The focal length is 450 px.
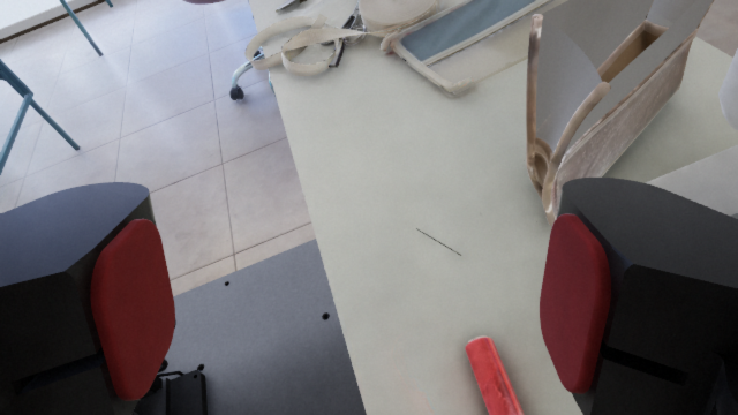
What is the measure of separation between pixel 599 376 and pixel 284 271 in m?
0.757

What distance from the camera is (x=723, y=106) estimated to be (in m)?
0.184

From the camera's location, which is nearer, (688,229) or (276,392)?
(688,229)

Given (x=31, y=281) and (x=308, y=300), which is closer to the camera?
(x=31, y=281)

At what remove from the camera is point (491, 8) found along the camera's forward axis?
1.699 feet

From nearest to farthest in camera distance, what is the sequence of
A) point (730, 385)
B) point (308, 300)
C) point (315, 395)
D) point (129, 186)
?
point (730, 385)
point (129, 186)
point (315, 395)
point (308, 300)

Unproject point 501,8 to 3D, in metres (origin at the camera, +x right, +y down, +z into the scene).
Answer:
(0.151, -0.227, 0.514)

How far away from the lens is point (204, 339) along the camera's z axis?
0.764 metres

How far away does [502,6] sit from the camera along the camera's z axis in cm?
51.6

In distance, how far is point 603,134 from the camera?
0.312 meters

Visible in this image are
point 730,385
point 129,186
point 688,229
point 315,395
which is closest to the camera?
point 730,385

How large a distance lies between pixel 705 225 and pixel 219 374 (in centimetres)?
74.5

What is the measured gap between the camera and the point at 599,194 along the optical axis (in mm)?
105

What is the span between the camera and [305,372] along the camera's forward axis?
0.683m

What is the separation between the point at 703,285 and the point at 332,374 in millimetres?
654

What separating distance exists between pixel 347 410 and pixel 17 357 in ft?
2.022

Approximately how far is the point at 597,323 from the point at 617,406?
0.056 ft

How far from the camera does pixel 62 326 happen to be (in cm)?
7.7

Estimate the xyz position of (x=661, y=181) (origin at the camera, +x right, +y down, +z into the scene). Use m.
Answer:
(0.162, -0.014, 0.250)

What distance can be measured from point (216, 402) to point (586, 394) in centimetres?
70.8

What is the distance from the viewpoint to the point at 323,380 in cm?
66.8

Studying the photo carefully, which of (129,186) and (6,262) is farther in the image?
(129,186)

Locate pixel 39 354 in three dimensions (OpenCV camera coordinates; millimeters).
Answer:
(-56, 25, 76)
